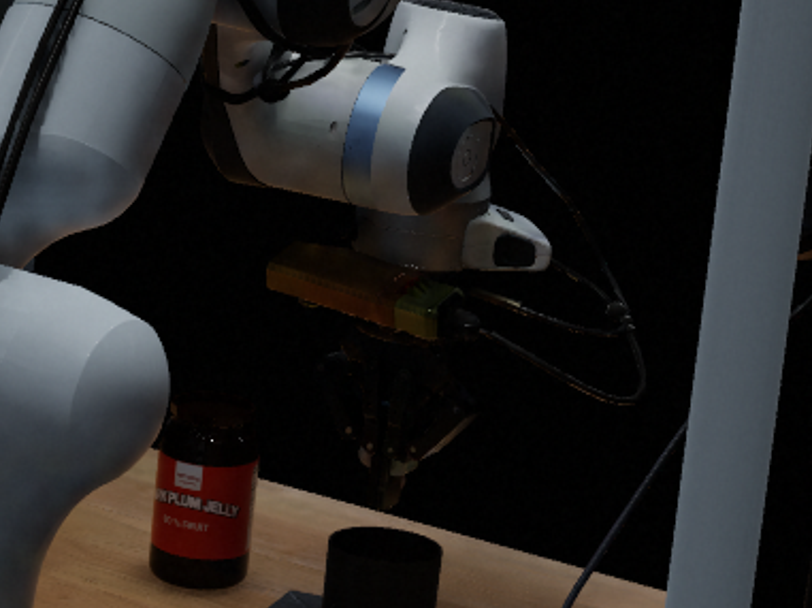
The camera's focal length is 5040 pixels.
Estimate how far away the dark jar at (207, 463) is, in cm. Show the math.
Physical span ~ 14.2 cm
Endpoints: (196, 590), (214, 392)
Span in the image = sqrt((214 - 196)**2 + (590 - 392)**2) = 199 px
Depth = focal length * physical span / span in the image = 5040 * 14.2 / 199 = 359.6 cm
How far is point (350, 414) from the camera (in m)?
3.465
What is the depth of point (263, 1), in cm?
290.5
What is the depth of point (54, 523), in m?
2.792
